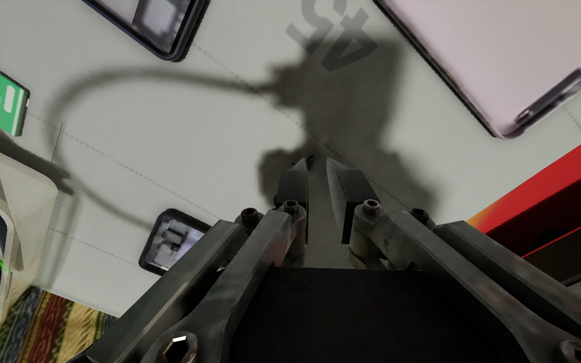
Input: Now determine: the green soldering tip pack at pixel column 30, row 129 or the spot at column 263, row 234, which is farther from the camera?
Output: green soldering tip pack at pixel column 30, row 129
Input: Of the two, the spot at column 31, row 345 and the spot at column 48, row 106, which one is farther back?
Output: spot at column 31, row 345
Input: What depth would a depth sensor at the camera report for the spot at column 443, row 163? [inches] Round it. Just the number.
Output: 6
